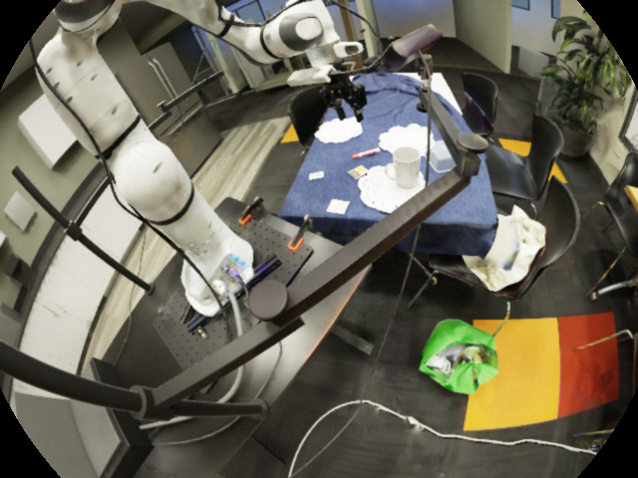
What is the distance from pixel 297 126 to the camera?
1.485 m

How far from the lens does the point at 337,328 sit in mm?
1230

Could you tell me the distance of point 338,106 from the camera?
59.2 centimetres

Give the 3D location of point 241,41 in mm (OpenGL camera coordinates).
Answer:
(-167, 427, -382)

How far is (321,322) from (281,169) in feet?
6.800

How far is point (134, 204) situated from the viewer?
0.272m

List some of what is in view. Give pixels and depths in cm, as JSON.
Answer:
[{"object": "mug", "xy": [410, 173], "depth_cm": 71.8}, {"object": "white doily", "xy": [336, 127], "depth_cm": 114.0}, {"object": "green bag", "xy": [459, 362], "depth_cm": 87.4}, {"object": "chair", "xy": [561, 232], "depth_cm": 52.0}]

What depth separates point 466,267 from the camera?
0.846 m

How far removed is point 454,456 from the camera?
0.707 m

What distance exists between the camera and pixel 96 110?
203mm

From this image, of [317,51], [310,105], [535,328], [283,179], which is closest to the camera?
[317,51]

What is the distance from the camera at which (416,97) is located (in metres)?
1.194

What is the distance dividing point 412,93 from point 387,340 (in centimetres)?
145.2

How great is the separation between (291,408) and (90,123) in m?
1.404

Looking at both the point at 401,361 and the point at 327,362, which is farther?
the point at 327,362

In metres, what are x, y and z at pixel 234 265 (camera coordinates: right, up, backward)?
(-0.193, -0.061, -0.531)

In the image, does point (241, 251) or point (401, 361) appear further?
point (401, 361)

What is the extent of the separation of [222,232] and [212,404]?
34.6cm
